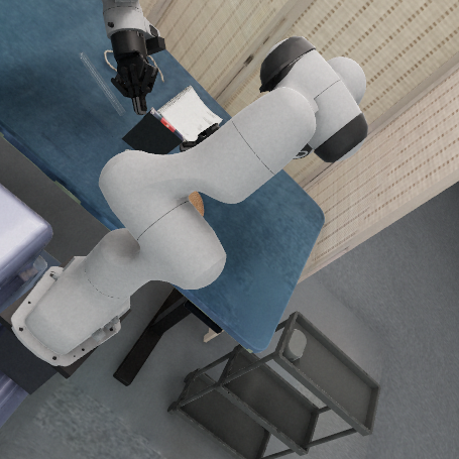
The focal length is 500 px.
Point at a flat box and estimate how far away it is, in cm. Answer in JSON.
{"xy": [164, 135], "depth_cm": 120.7}
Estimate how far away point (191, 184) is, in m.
0.77
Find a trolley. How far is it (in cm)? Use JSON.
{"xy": [254, 384], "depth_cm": 178.6}
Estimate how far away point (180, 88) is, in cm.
160.1
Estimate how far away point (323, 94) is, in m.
0.80
